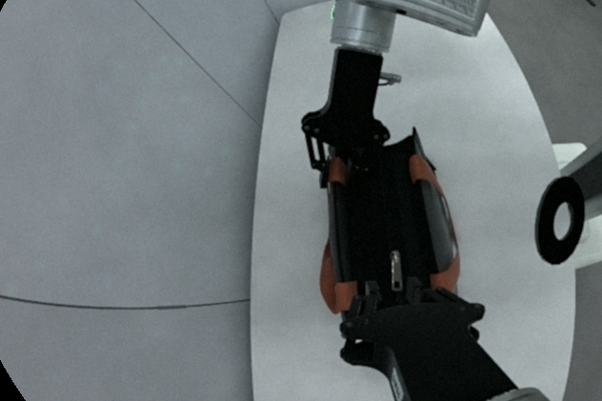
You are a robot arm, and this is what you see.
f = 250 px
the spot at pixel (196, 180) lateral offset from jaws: Left by 11 in
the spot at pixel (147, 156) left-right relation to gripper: Left
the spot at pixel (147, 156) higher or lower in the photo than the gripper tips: Higher
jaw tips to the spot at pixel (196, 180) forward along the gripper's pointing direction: 7 in
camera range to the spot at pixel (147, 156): 11 in
